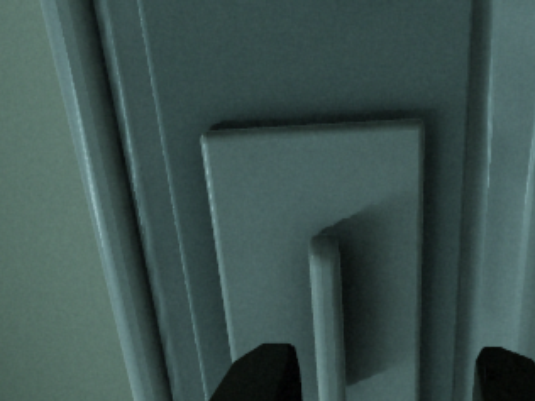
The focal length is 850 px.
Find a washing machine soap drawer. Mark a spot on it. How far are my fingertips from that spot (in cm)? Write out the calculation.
Where the fingertips would meet: pixel (388, 375), depth ≈ 15.9 cm
Washing machine soap drawer: pixel (317, 242), depth ≈ 19.5 cm
Forward = object depth − fingertip depth = 19.5 − 15.9 = 3.6 cm
Right of the fingertips ≈ -1.6 cm
Down from the fingertips ≈ -2.8 cm
Total distance = √(forward² + right² + down²) = √(3.6² + (-1.6)² + (-2.8)²) = 4.8 cm
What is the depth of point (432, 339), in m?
0.227
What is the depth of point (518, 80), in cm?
18.0
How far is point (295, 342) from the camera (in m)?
0.216
